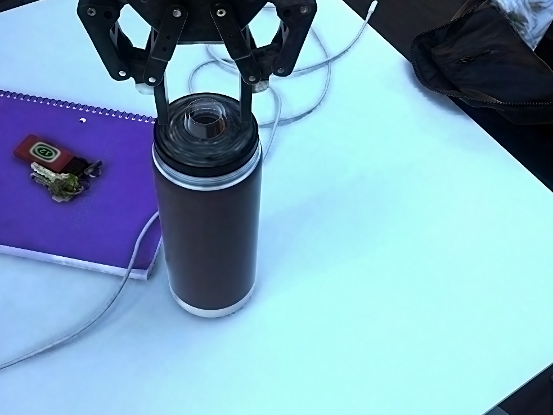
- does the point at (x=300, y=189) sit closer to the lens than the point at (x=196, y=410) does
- No.
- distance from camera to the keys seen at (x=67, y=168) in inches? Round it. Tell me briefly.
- Approximately 28 in.
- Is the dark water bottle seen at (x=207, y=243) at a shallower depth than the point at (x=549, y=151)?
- Yes.
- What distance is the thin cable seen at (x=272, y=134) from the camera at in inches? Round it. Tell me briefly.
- 30 in from the camera.
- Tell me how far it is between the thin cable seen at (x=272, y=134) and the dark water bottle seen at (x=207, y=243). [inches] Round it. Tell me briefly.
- Straight line: 11 in.
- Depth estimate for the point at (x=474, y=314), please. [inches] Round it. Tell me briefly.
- 26 in, roughly.
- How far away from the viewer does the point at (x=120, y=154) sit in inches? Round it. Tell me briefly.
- 29 in, roughly.
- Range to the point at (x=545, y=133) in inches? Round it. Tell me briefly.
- 32 in, roughly.
